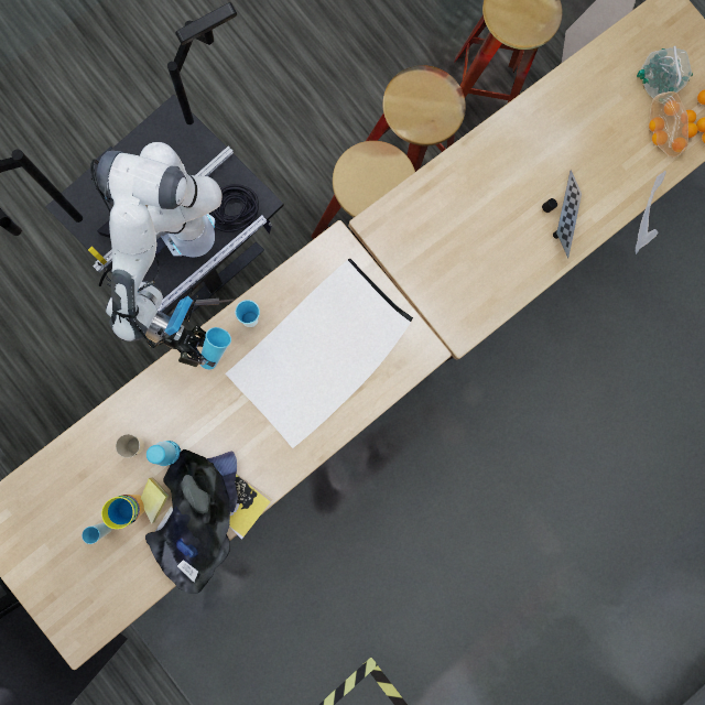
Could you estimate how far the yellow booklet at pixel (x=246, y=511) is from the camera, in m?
2.20m
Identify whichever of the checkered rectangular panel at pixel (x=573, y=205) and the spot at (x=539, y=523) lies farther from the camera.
the spot at (x=539, y=523)
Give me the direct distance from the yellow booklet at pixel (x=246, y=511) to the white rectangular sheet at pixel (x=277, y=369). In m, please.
0.47m
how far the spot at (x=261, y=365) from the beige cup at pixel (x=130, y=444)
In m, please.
0.49m
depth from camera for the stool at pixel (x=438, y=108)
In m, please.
2.75m
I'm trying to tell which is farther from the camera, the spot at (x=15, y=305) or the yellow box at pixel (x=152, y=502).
the spot at (x=15, y=305)
